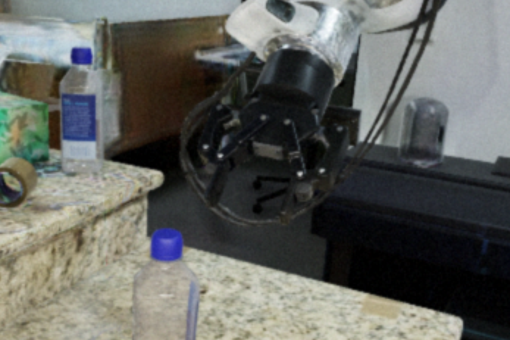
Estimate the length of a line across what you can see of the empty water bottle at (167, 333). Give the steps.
Physical size ≈ 5.9 cm
Edges: (132, 333), (195, 334)
Size in the image = √((195 − 132)² + (334 − 333)²) = 63 px
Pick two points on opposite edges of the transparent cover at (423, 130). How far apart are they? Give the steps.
Physical size ≈ 17.6 cm
Edges: (419, 163), (429, 97)
Size in the image = √((429 − 419)² + (163 − 97)²) = 67 px
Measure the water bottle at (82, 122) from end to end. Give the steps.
Physical size ≈ 15.5 cm
Edges: (82, 65), (82, 171)
Size in the image = 171 − 65 = 106 px
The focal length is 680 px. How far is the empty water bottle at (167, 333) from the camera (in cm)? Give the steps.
Depth = focal length × physical size ÷ size in the image = 680 × 5.9 ÷ 63 = 63.7 cm
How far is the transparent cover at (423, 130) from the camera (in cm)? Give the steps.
Depth = focal length × physical size ÷ size in the image = 680 × 17.6 ÷ 67 = 178.6 cm
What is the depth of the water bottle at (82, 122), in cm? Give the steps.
Depth = focal length × physical size ÷ size in the image = 680 × 15.5 ÷ 106 = 99.4 cm
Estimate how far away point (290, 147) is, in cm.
63.9
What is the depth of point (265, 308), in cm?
89.0
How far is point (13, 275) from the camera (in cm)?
80.8
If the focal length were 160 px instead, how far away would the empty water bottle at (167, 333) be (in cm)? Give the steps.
Depth = focal length × physical size ÷ size in the image = 160 × 5.9 ÷ 63 = 15.0 cm
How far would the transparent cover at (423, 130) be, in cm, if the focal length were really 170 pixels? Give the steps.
Depth = focal length × physical size ÷ size in the image = 170 × 17.6 ÷ 67 = 44.7 cm
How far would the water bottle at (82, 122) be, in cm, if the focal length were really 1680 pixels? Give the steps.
Depth = focal length × physical size ÷ size in the image = 1680 × 15.5 ÷ 106 = 245.7 cm
